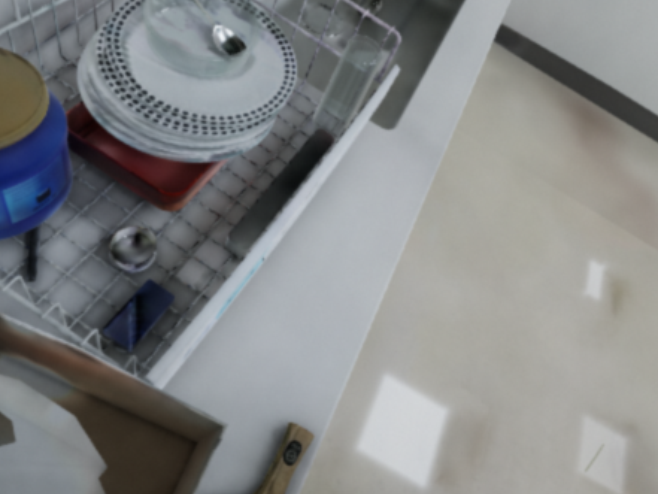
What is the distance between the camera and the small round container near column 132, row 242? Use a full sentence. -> The distance between the lens and the small round container near column 132, row 242 is 673 mm.
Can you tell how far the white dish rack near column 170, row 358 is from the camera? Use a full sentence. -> The camera depth at the white dish rack near column 170, row 358 is 509 mm.
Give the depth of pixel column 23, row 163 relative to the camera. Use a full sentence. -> Seen from the camera, pixel column 23, row 163 lies at a depth of 541 mm.
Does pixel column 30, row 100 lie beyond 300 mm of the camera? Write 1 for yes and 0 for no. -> 1
